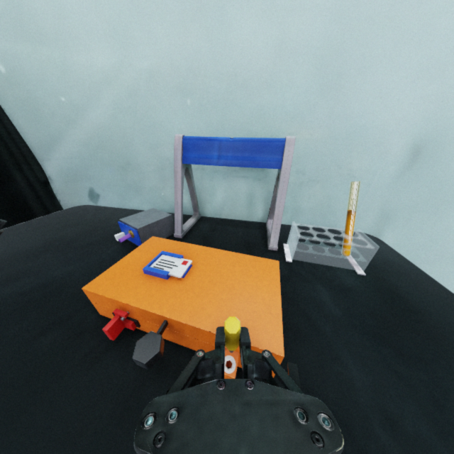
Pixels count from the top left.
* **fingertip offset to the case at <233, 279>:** 0.6 cm to the right, 1.9 cm up, 9.3 cm forward
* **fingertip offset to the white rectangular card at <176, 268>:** 8.7 cm to the left, 3.5 cm up, 10.1 cm forward
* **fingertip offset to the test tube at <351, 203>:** 27.9 cm to the right, 15.6 cm up, 19.3 cm forward
